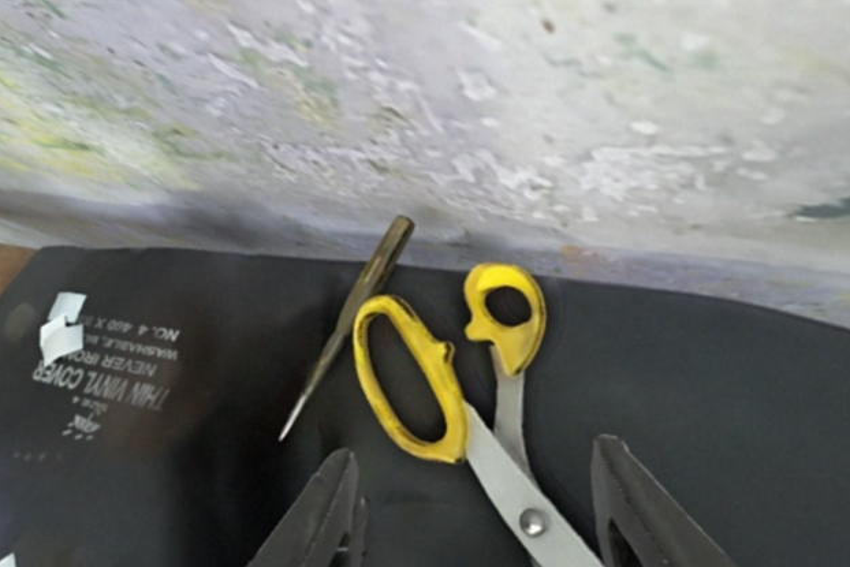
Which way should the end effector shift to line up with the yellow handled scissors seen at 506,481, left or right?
For the yellow handled scissors, it's right.
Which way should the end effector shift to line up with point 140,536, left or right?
For point 140,536, it's left.
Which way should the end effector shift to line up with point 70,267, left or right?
For point 70,267, it's left.
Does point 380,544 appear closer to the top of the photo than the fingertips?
No.
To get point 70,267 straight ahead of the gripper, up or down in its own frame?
For pointing at point 70,267, the required vertical shift in the gripper's own frame is down.
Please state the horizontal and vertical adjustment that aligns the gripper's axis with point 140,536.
The gripper should go 0.172 metres left and 0.166 metres down.
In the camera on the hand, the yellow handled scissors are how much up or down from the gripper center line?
Jog 0.095 metres down.
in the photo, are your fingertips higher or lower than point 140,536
The fingertips are higher in the photo.
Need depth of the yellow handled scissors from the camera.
I'd say 0.198 metres.
